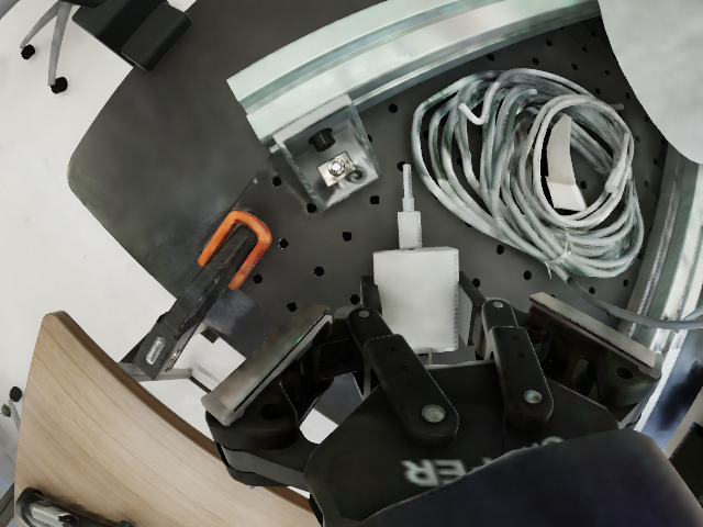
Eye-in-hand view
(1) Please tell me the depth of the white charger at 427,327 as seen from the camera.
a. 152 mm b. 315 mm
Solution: a
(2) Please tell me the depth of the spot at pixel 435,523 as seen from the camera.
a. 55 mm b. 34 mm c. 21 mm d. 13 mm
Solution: b
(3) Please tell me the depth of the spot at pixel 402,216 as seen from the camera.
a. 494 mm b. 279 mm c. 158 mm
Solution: c
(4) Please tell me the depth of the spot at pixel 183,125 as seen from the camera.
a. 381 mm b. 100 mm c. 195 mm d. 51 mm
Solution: c
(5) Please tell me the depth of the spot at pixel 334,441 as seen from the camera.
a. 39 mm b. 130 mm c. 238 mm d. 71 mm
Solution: d
